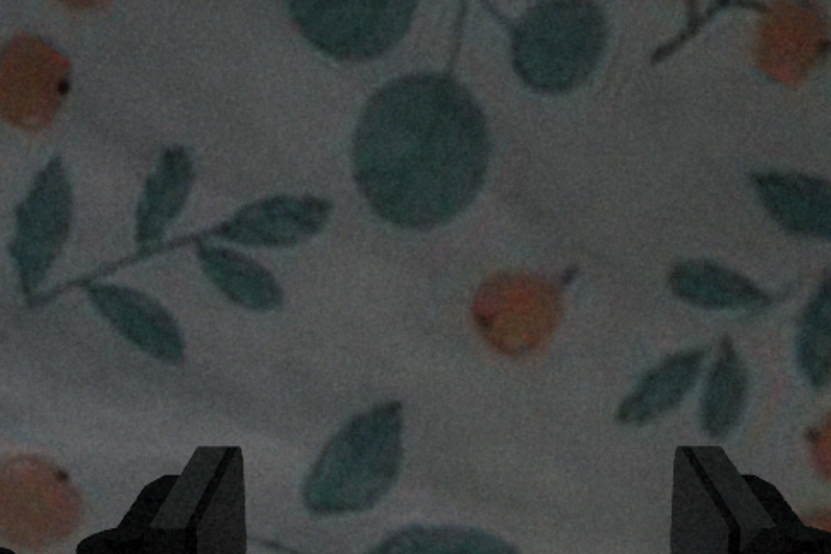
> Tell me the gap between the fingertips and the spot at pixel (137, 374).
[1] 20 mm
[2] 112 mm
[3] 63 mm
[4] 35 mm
2
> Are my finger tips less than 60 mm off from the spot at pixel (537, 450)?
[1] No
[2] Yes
1
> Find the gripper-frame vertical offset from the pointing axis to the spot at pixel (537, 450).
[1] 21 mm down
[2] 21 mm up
1
